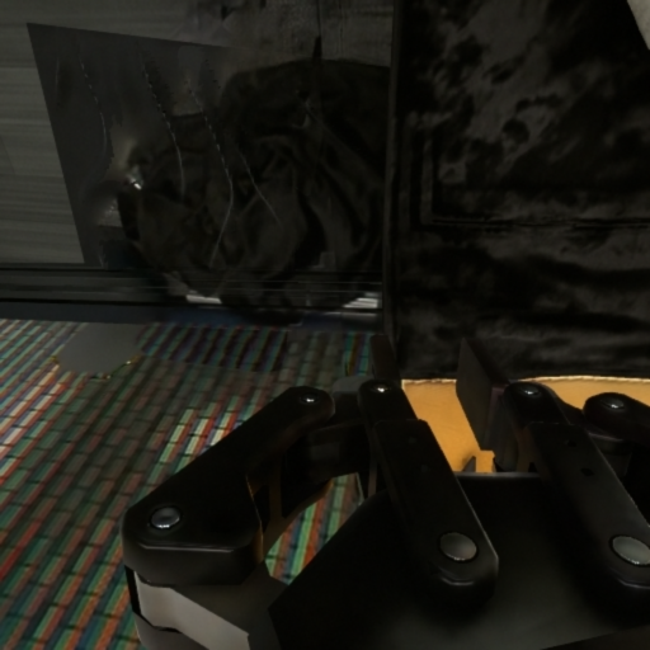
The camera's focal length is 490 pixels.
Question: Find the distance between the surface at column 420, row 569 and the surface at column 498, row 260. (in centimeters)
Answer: roughly 16.0 cm

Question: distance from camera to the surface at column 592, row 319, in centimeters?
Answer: roughly 21.4 cm

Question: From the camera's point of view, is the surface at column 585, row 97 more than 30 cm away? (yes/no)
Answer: no

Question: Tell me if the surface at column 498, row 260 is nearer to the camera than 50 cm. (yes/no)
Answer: yes

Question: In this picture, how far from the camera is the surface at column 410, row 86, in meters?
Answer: roughly 0.174 m

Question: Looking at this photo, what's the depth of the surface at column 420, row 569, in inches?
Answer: roughly 2.8 in

